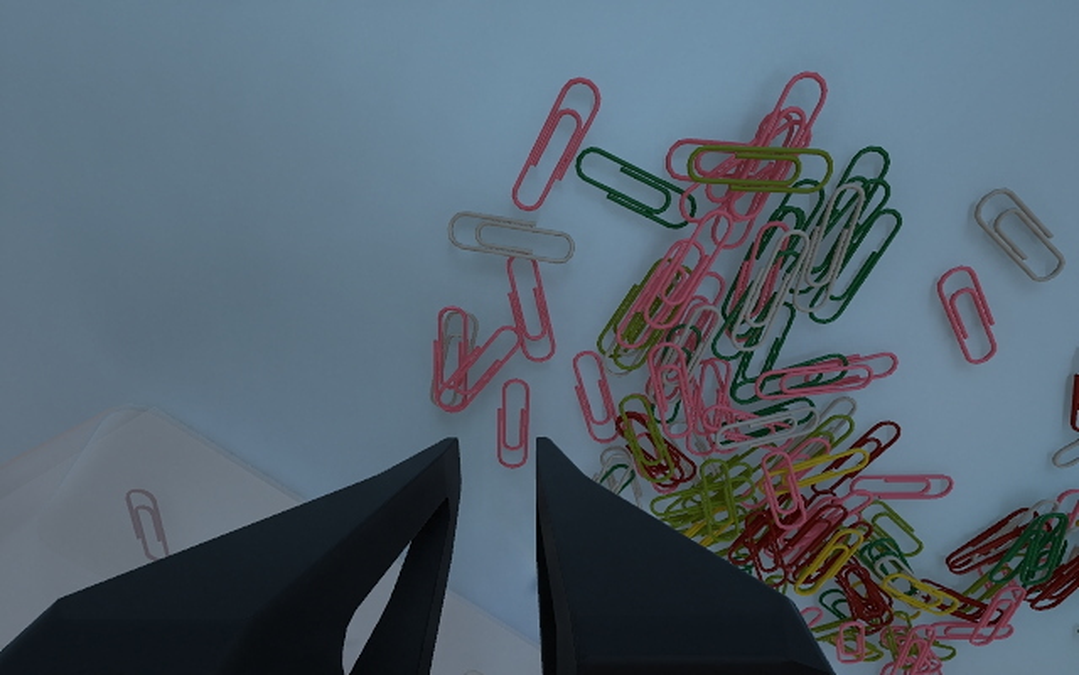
> Sanity check: how long is the olive paper clip at column 779, row 152 really?
Probably 29 mm.
> Could you estimate how far the pink paper clip at column 523, row 431 is from the camera?
128 mm from the camera.
> How far away from the viewer does the yellow paper clip at column 805, row 481 sit?
126 mm, roughly.
